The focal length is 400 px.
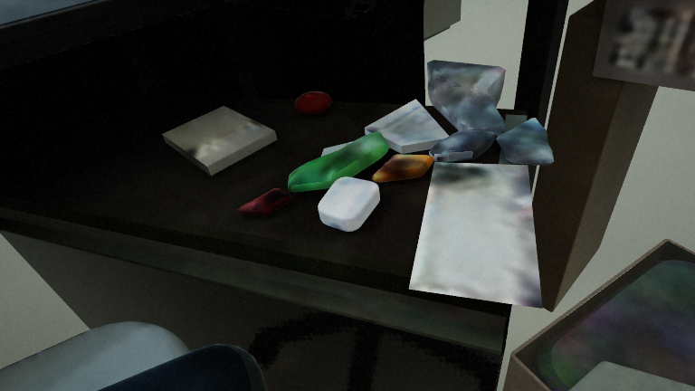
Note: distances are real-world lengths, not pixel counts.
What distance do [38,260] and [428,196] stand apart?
0.448 meters

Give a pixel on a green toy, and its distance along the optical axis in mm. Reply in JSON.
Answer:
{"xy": [347, 159], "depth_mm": 347}

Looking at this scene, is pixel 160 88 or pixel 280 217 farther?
pixel 160 88

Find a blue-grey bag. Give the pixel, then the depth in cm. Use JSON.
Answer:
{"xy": [456, 84], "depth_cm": 41.2}

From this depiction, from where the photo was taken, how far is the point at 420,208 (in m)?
0.315

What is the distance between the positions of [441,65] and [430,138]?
0.361 feet

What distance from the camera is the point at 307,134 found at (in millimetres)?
434

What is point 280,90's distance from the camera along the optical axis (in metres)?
0.594

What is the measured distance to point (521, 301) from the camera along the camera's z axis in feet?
0.753

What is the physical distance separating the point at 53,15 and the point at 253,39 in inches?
10.07

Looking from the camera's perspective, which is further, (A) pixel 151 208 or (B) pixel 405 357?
(A) pixel 151 208

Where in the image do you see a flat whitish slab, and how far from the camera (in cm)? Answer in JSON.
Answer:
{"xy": [482, 214], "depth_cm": 28.9}

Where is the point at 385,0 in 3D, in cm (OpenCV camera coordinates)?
(4.2, -21.8, 44.5)

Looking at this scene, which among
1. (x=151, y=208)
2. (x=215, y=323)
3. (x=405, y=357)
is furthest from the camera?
(x=215, y=323)

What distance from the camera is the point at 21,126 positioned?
94.9 centimetres

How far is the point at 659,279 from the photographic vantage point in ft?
1.514

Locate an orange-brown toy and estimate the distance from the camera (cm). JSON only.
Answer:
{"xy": [404, 163], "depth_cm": 33.9}

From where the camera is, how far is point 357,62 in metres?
0.537

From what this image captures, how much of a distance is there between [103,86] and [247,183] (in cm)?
89.2

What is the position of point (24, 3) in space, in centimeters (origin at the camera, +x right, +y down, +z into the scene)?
(-30.3, -18.0, 37.4)

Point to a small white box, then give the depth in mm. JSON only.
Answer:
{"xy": [346, 208], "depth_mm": 303}

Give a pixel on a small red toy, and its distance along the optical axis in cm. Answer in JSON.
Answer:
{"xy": [270, 205], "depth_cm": 32.9}

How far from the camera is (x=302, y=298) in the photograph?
30.5 centimetres
